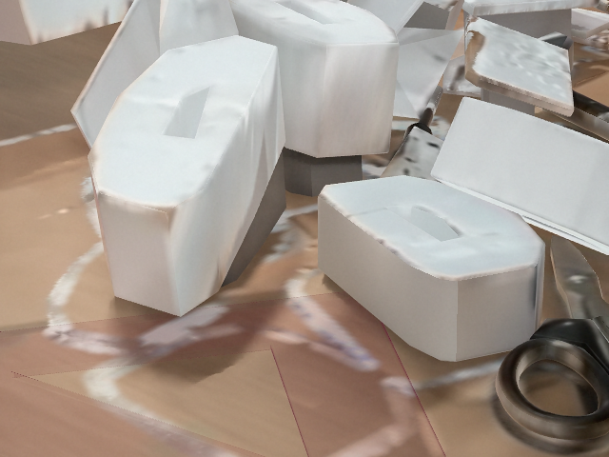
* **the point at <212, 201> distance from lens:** 41.6cm
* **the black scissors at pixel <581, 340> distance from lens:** 39.6cm
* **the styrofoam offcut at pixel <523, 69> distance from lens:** 52.1cm
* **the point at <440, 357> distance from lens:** 39.7cm
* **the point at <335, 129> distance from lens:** 48.2cm
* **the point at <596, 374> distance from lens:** 38.3cm
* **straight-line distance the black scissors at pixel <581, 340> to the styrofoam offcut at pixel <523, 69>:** 14.6cm
